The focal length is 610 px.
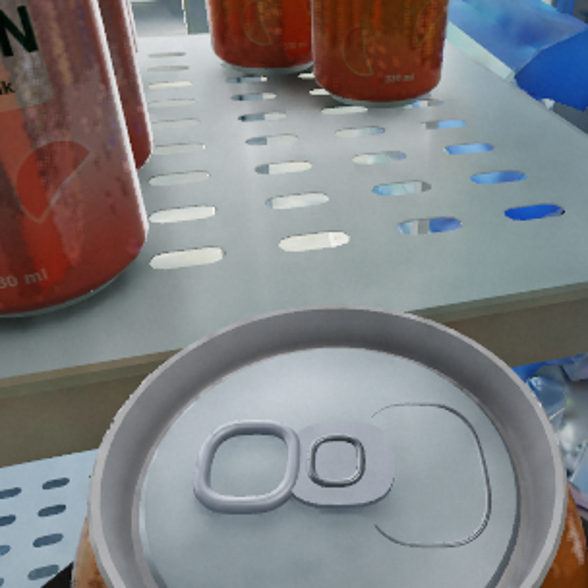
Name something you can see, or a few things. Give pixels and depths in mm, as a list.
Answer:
- orange can (382,581): 61 mm

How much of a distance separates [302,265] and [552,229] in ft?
0.282

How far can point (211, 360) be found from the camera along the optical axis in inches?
3.47

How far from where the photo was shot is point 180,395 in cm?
8.6

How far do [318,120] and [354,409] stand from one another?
0.735 ft

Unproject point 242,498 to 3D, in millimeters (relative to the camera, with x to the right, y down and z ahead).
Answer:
(-5, 23, 69)

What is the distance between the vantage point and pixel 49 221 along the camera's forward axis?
0.499 ft

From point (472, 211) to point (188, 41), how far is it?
0.267 meters

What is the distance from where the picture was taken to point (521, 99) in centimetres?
29.9

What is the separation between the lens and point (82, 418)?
0.159m

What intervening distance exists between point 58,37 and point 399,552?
4.99 inches

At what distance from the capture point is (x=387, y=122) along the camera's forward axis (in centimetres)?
27.9

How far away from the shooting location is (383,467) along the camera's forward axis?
0.233 feet

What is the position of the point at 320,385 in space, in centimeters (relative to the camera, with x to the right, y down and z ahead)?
(0.4, 1.3, 8.5)

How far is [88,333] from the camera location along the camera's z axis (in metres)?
0.165
